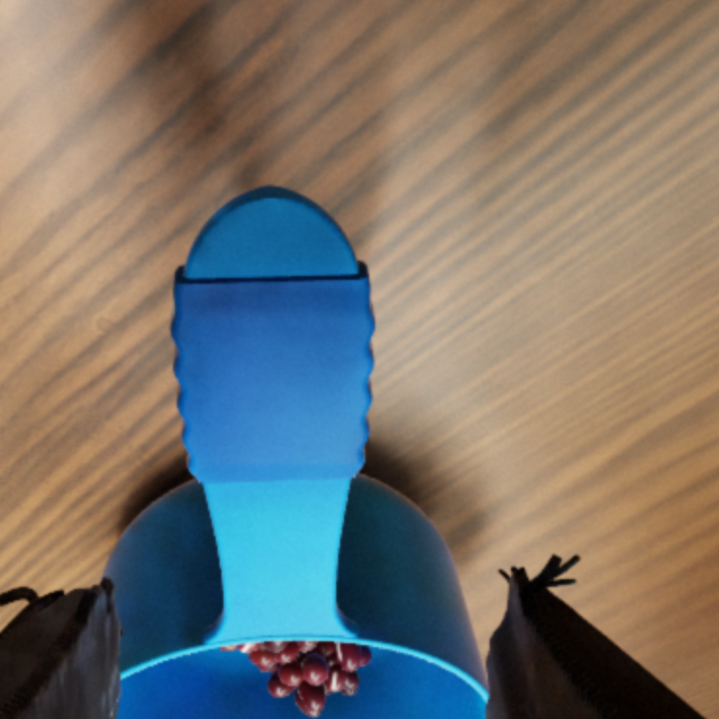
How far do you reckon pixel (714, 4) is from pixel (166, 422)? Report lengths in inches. Roughly 5.1 inches in a straight line.
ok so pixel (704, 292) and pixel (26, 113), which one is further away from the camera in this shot Pixel (704, 292), it's more distant.
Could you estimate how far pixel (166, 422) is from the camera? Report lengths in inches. I'd say 7.4 inches.
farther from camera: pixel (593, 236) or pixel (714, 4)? The farther one is pixel (593, 236).
